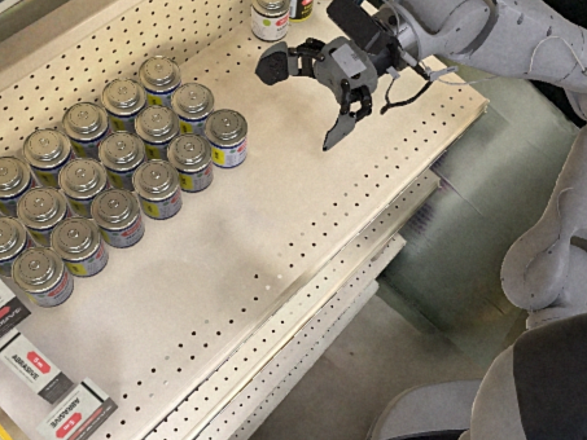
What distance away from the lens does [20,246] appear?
1007 mm

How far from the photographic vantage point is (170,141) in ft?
3.62

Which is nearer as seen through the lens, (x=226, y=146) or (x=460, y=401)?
(x=226, y=146)

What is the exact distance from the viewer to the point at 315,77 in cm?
85.3

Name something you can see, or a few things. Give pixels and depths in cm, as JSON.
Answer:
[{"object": "short metal can", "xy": [166, 203], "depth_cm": 107.3}]

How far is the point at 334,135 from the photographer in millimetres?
800

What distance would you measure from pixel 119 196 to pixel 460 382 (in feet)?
3.96

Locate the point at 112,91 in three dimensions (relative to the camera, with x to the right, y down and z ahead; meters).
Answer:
(-0.279, -0.199, 1.108)

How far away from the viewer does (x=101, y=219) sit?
1.03 metres

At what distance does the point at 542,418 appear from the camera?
0.63 m

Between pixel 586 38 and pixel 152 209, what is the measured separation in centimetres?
66.5

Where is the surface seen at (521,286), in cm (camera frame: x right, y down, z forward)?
(33.5, 9.8, 100.1)

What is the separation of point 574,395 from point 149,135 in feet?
2.42

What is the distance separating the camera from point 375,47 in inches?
28.80

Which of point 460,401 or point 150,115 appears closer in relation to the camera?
point 150,115

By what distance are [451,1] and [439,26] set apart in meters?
0.03

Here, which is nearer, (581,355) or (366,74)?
(581,355)

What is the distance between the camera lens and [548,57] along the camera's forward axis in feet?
2.93
